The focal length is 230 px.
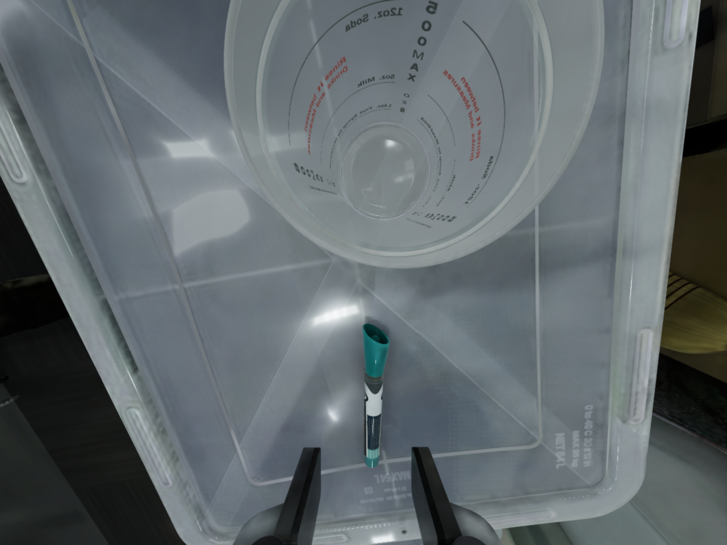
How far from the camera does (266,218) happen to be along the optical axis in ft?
0.57

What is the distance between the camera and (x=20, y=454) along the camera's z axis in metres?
1.01

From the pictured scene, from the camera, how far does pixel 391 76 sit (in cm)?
11.5

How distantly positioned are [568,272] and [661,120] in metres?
0.10

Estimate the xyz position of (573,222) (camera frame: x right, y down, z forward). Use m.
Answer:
(0.153, -0.036, 0.168)

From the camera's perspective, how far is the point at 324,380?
206 millimetres

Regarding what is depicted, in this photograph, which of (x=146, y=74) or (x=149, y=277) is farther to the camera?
(x=149, y=277)

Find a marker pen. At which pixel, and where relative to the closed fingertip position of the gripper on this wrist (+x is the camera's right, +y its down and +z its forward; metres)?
[371,460], offset (0.005, 0.079, 0.100)

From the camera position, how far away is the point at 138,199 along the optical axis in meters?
0.17

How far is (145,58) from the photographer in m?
0.15

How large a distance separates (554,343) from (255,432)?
273mm

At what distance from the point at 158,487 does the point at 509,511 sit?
1.084ft

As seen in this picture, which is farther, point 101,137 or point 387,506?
point 387,506

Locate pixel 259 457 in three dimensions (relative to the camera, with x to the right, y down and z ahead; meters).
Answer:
(-0.099, 0.176, 0.219)

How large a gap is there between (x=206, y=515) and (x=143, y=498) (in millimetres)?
1431

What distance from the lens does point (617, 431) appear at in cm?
19.8

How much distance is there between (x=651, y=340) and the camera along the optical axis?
0.18m
